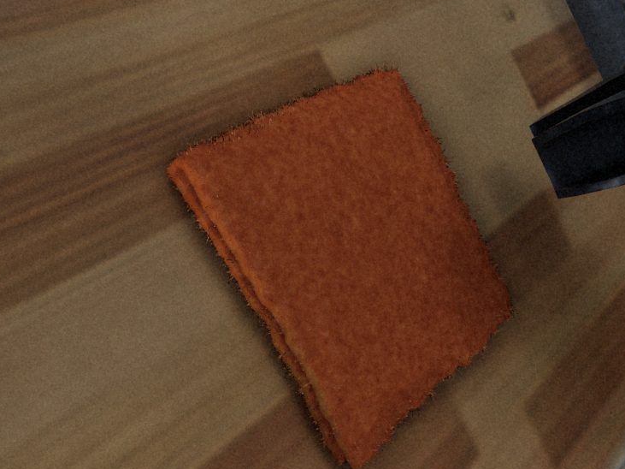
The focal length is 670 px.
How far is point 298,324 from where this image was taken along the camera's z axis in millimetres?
187

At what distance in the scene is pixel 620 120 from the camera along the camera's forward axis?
0.656ft

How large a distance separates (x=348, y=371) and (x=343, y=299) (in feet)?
0.07

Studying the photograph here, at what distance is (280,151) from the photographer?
198 millimetres

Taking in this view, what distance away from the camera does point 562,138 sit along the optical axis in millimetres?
207

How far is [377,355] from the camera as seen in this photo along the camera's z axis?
0.657 feet

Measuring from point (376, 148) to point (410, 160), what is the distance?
1.5 cm

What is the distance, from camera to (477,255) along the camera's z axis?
0.24 meters

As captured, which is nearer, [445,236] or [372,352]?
[372,352]

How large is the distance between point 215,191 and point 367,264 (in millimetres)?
55

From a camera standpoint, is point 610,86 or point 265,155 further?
point 610,86

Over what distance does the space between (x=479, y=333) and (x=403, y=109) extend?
0.08 m

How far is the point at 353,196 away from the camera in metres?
0.21

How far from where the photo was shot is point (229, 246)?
0.18 m

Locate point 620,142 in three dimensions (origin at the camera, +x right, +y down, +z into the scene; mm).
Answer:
(91, -27, 202)

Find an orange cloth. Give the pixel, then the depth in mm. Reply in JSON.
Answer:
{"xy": [402, 242], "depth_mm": 218}

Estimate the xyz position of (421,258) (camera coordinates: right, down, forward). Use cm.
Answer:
(3.6, 0.8, 22.2)
